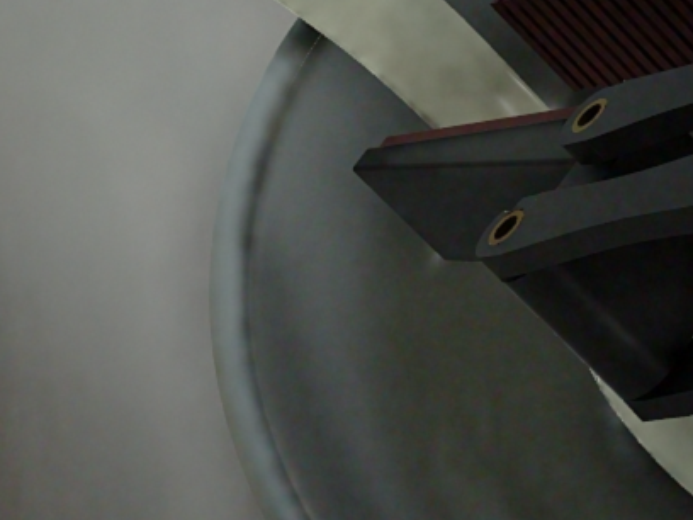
[INFO] the point at <680, 163> distance from the point at <433, 508> (cm): 14.2
[INFO] camera-to-point at <0, 82> distance (cm): 47.7
[INFO] sensor-to-point at <568, 469> distance (cm): 43.6
[INFO] the point at <680, 163> camera range (cm): 29.5
[INFO] Euclidean the point at <568, 469>–the point at <31, 425> (cm): 9.6
[INFO] the point at <31, 425> camera range (cm): 44.9
[INFO] distance from camera to the point at <433, 508> (cm): 42.4
